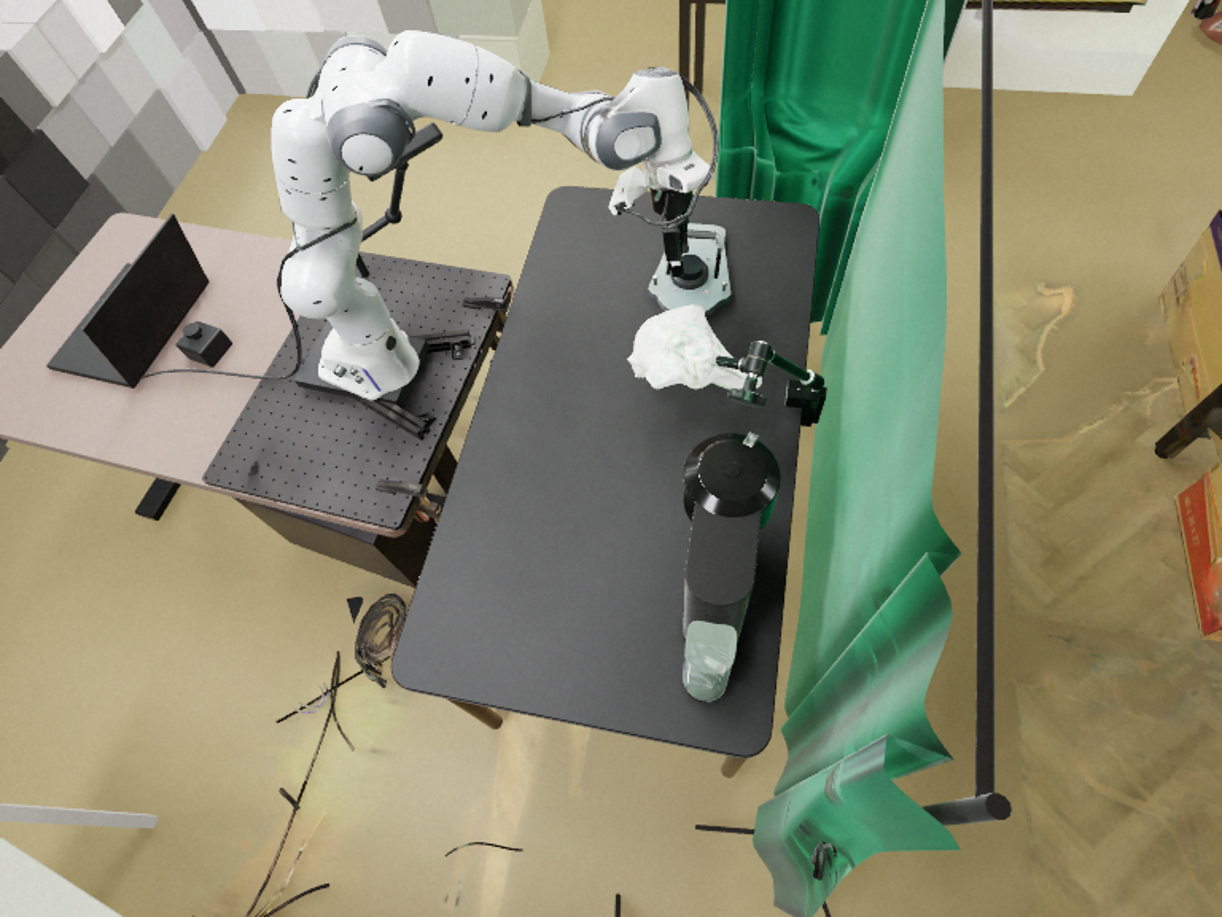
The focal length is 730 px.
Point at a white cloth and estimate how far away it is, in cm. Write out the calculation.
Location: (680, 341)
Opposite edges: (686, 385), (688, 305)
Apparent size = √((688 − 686)² + (385 − 305)²) = 80 px
Actual size ≈ 16.1 cm
Distance from the camera = focal length × actual size ÷ apparent size = 730 × 16.1 ÷ 80 = 146.9 cm
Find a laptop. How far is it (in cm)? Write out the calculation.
Location: (113, 339)
Opposite edges: (88, 378), (191, 248)
Apparent size = √((191 − 88)² + (378 − 248)²) = 166 px
Actual size ≈ 38.8 cm
Distance from the camera = focal length × actual size ÷ apparent size = 730 × 38.8 ÷ 166 = 170.6 cm
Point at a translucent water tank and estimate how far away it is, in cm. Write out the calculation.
Location: (713, 664)
Opposite edges: (684, 658), (731, 665)
Apparent size = √((731 − 684)² + (665 − 658)²) = 48 px
Actual size ≈ 6.9 cm
Distance from the camera = focal length × actual size ÷ apparent size = 730 × 6.9 ÷ 48 = 104.9 cm
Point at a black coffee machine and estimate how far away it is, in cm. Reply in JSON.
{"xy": [727, 521], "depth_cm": 109.9}
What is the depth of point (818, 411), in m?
1.54
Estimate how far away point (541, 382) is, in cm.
161.0
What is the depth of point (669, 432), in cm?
152.3
